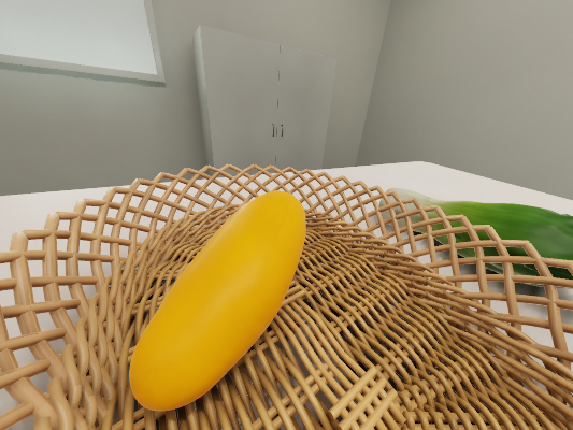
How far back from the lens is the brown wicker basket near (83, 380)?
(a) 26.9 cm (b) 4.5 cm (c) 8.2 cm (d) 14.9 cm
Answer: (c)
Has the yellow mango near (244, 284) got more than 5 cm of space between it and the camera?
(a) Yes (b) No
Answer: (a)
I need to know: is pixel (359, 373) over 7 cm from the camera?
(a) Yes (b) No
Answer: (a)
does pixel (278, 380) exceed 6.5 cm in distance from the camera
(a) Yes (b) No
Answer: (a)
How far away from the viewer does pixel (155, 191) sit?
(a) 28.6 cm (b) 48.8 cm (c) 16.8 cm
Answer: (a)
